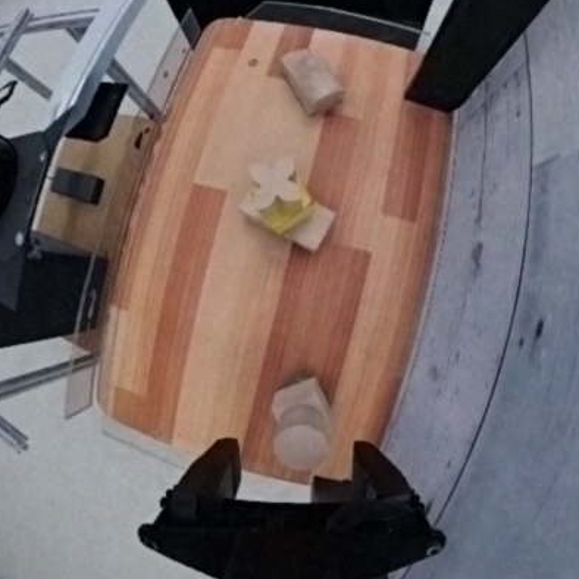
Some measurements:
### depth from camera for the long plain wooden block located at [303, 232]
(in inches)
8.5 in

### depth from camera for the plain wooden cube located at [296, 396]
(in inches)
7.8 in

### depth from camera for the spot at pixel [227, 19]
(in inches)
9.5 in

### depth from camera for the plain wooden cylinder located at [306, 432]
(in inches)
6.3 in

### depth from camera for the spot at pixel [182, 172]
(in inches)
9.8 in

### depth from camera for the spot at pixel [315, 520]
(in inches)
3.9 in

